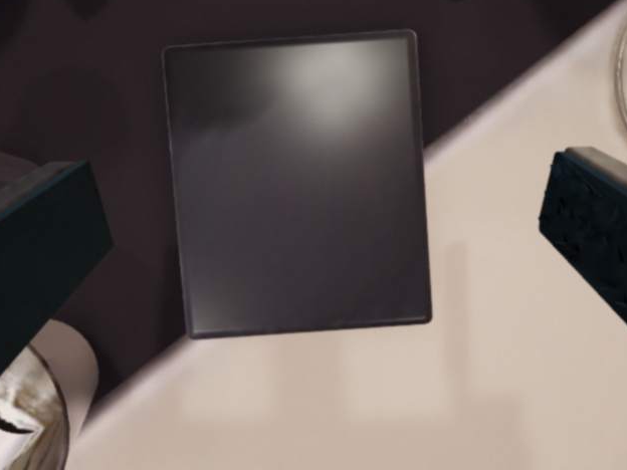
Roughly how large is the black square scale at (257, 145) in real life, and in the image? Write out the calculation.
True size ≈ 10.0 cm
Edges: (288, 38), (309, 332)
Apparent size = sqrt((309 - 288)^2 + (332 - 38)^2) = 295 px
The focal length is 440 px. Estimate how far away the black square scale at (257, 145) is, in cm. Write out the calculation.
Depth = focal length * true size / apparent size = 440 * 10.0 / 295 = 14.9 cm
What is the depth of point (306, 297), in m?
0.15
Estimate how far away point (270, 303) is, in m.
0.15
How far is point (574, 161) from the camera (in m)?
0.08
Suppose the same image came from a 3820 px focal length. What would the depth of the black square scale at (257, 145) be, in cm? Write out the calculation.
Depth = focal length * true size / apparent size = 3820 * 10.0 / 295 = 129.5 cm
